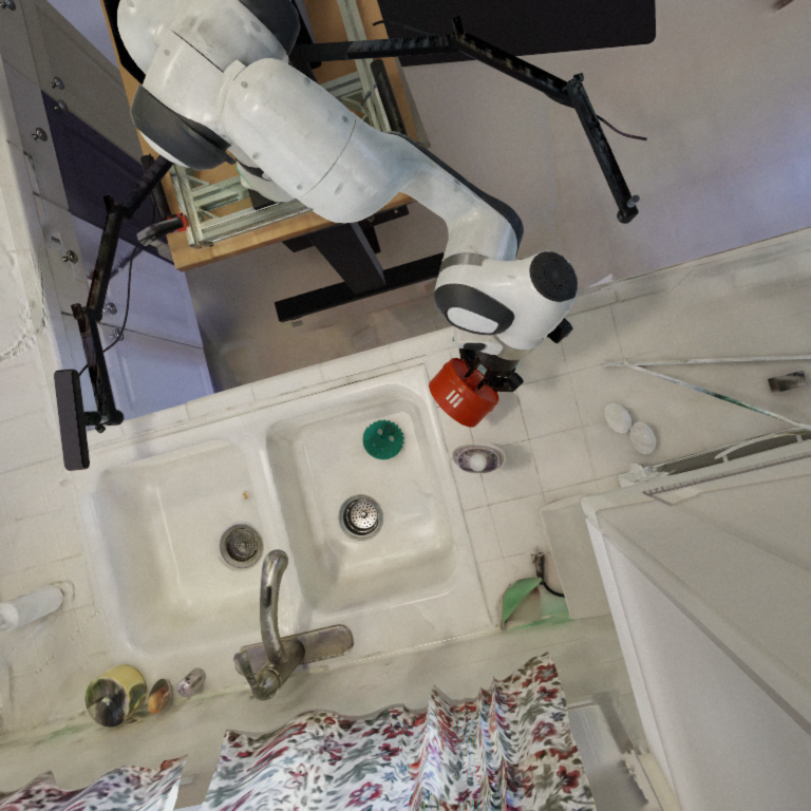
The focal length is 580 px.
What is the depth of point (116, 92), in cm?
198.4
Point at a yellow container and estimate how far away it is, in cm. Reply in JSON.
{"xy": [121, 691], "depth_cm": 121.9}
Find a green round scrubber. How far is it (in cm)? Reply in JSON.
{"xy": [374, 451], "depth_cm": 139.4}
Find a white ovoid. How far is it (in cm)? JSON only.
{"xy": [645, 441], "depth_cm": 111.0}
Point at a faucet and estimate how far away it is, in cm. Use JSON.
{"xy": [309, 647], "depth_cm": 122.9}
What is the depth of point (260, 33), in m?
0.596
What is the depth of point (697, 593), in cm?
33.1
